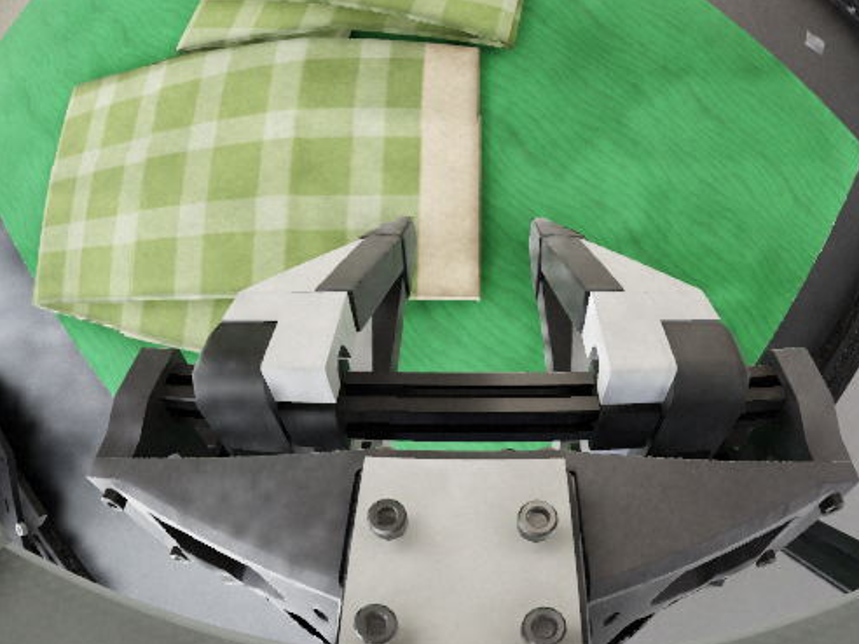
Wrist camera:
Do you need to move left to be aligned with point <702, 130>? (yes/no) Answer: No
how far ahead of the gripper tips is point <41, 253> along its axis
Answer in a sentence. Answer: In the gripper's forward direction, the gap from the tips to point <41, 253> measures 16 millimetres.
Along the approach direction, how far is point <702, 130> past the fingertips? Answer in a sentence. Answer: Along where the gripper points, the separation between its tips and point <702, 130> is 62 millimetres.
